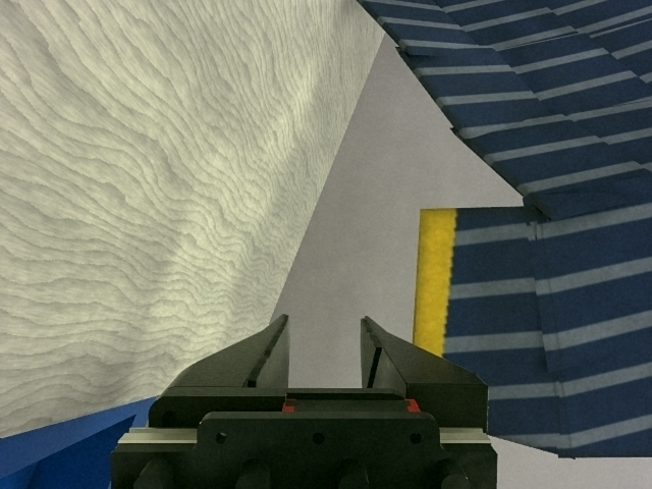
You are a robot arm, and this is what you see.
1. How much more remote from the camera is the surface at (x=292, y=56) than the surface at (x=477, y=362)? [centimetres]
Looks like 3.4 centimeters.
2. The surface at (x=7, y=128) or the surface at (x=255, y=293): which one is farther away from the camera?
The surface at (x=255, y=293), by depth.
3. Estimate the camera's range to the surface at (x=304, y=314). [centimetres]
Roughly 61.5 centimeters from the viewpoint.
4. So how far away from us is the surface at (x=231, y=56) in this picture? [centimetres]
The surface at (x=231, y=56) sits about 18.6 centimeters away.
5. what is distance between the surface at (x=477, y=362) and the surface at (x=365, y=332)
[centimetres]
roughly 8.1 centimeters
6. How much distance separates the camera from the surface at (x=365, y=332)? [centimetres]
Maybe 16.4 centimeters.
